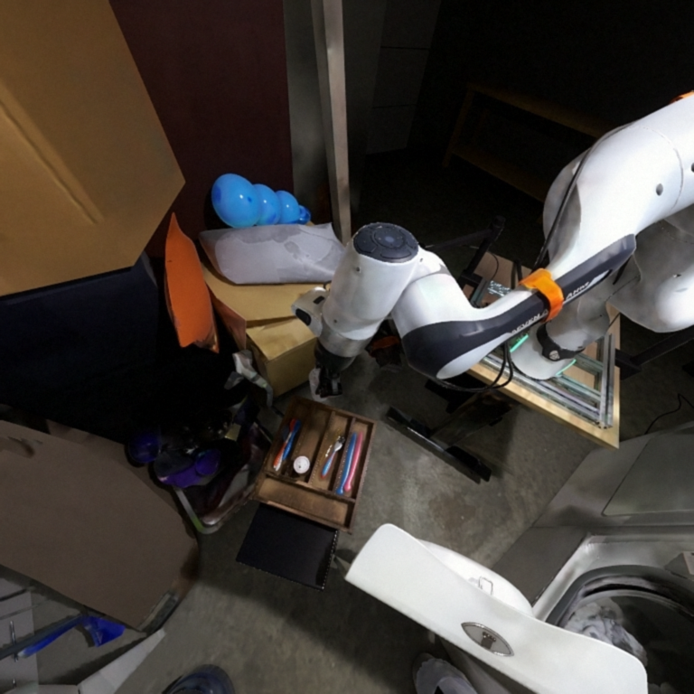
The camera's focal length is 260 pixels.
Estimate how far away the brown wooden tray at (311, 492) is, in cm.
75.4
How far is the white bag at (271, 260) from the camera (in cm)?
82.0
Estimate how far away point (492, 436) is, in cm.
160.6
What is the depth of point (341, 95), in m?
0.85
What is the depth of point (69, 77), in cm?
45.0
